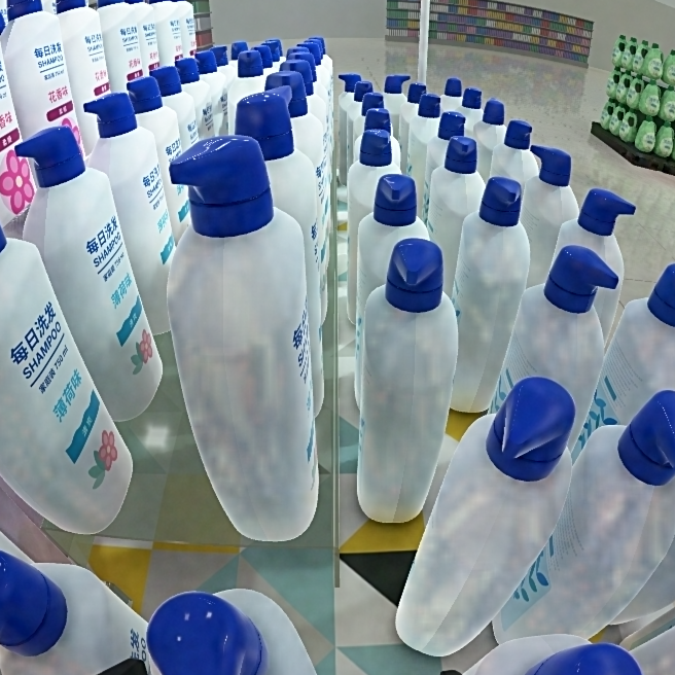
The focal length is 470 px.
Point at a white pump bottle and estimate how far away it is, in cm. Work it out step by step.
Position in the image: (271, 406)
Endpoints: (172, 343), (309, 334)
Size in the image = sqrt((309 - 172)^2 + (343 - 334)^2) = 137 px
True size ≈ 6.3 cm
Depth = focal length * true size / size in the image = 470 * 6.3 / 137 = 21.6 cm
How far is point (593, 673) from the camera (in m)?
0.104
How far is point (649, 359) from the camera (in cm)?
28.5
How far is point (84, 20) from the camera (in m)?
0.362
